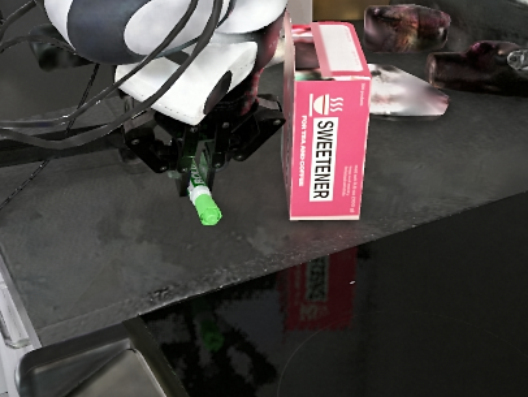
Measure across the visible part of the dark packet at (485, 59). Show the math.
Actual size ≈ 6.3 cm
Edges: (482, 94), (487, 40)
Size in pixels = sqrt((487 - 482)^2 + (94 - 40)^2) = 54 px
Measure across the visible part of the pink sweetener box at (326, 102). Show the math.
Actual size ≈ 19.0 cm
Edges: (324, 219), (328, 22)
Size in pixels = sqrt((328 - 324)^2 + (219 - 22)^2) = 197 px
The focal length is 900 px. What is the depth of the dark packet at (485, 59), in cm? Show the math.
Distance = focal length * actual size / size in pixels = 900 * 6.3 / 54 = 105.0 cm
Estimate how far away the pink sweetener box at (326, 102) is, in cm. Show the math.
Distance = focal length * actual size / size in pixels = 900 * 19.0 / 197 = 86.8 cm
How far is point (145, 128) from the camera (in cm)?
69.8
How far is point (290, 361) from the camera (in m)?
0.691
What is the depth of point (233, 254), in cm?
81.7
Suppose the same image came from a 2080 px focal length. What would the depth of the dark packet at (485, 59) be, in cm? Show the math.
Distance = focal length * actual size / size in pixels = 2080 * 6.3 / 54 = 242.7 cm
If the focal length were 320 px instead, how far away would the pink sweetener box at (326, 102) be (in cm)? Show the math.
Distance = focal length * actual size / size in pixels = 320 * 19.0 / 197 = 30.9 cm
